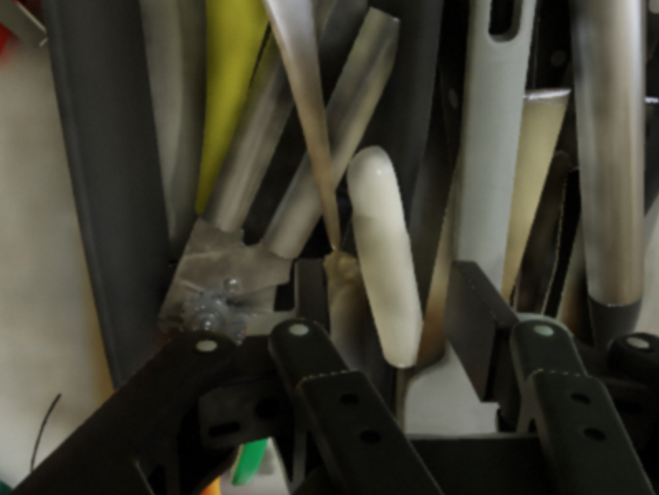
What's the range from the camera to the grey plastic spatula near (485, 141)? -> The camera is separated from the grey plastic spatula near (485, 141) by 21.7 cm.
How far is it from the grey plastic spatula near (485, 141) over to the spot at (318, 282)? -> The estimated distance from the spot at (318, 282) to the grey plastic spatula near (485, 141) is 9.8 cm.
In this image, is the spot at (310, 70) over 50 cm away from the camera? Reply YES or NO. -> NO.
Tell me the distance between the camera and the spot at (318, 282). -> From where the picture was taken, the spot at (318, 282) is about 15.1 cm away.
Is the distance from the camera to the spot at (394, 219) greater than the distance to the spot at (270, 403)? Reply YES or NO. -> YES.
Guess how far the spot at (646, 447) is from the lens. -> The estimated depth of the spot at (646, 447) from the camera is 13.0 cm.
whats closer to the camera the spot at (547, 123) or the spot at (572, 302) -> Between the spot at (547, 123) and the spot at (572, 302), the one that comes first in depth is the spot at (547, 123).
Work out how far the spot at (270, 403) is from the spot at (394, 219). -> The spot at (270, 403) and the spot at (394, 219) are 13.8 cm apart.
